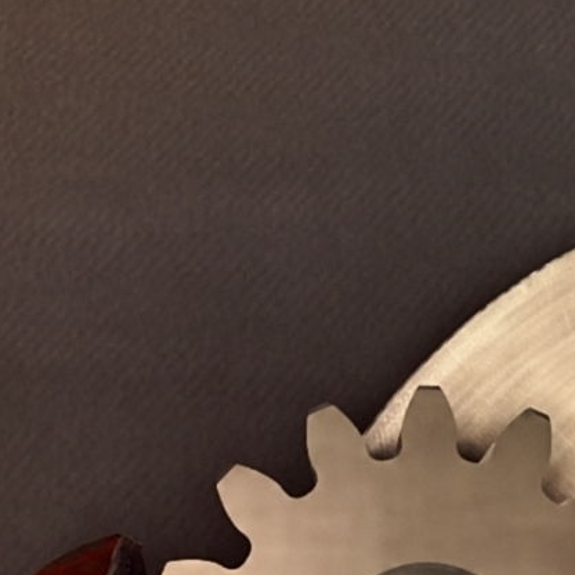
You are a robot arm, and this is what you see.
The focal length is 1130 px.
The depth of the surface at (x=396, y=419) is 12 cm.
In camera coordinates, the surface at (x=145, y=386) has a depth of 13 cm.
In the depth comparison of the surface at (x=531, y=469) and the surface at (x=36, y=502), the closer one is the surface at (x=531, y=469).
